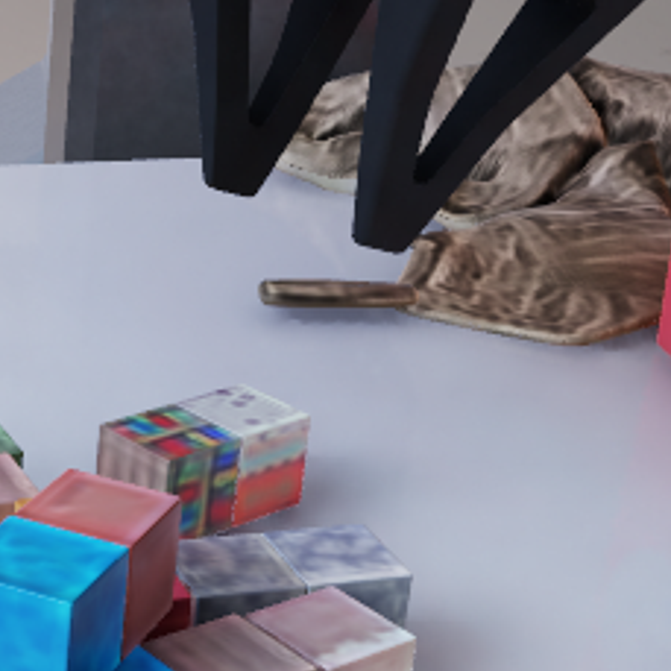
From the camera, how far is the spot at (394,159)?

375 mm

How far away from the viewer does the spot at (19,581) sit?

274 mm

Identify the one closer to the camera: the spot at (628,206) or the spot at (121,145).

the spot at (628,206)

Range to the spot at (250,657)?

302 mm

